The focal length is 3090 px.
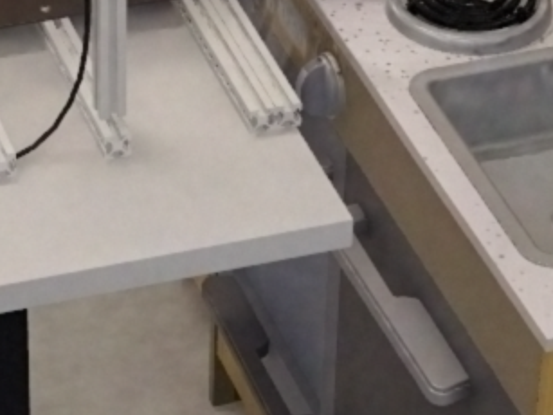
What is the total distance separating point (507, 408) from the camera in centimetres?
224.1

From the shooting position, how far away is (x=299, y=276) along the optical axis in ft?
8.874

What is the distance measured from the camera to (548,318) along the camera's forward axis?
2151 millimetres

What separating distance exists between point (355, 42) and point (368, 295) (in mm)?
201

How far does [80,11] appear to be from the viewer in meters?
2.335

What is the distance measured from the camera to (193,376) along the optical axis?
3044 mm

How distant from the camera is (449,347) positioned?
2333 millimetres

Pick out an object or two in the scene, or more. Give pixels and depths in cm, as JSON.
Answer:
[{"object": "cabinet door", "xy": [400, 361], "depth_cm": 244.8}, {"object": "gray door", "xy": [294, 338], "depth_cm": 275.4}]

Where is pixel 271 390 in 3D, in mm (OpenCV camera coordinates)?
(-5, 161, 2727)

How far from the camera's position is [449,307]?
2318 mm

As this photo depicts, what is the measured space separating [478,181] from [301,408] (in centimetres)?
50.9

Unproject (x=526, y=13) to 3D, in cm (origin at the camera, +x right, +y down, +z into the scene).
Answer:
(19.7, -15.3, 243.7)

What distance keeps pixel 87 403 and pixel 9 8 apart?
2.466ft

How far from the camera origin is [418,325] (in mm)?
2353

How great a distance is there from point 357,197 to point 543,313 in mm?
352
